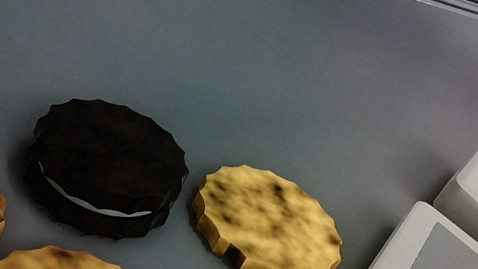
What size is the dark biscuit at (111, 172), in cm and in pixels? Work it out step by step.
Actual size ≈ 4.2 cm
Endpoints: (34, 137), (174, 201)
Size in pixels = √((174 − 34)² + (201 − 137)²) = 154 px
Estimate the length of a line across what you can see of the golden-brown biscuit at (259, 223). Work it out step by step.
Actual size ≈ 5.0 cm
Endpoints: (197, 193), (338, 263)
Size in pixels = √((338 − 197)² + (263 − 193)²) = 157 px
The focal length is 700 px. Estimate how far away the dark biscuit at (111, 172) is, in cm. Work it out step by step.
Distance from the camera = focal length × actual size / size in pixels = 700 × 4.2 / 154 = 19.1 cm
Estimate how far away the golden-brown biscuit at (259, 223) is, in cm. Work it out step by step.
Distance from the camera = focal length × actual size / size in pixels = 700 × 5.0 / 157 = 22.3 cm
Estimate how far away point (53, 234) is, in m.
0.188
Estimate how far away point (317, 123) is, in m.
0.308
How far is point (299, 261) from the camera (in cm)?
21.3
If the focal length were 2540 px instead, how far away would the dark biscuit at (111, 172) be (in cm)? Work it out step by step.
Distance from the camera = focal length × actual size / size in pixels = 2540 × 4.2 / 154 = 69.3 cm
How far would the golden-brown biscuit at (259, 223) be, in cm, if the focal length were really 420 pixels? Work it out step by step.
Distance from the camera = focal length × actual size / size in pixels = 420 × 5.0 / 157 = 13.4 cm
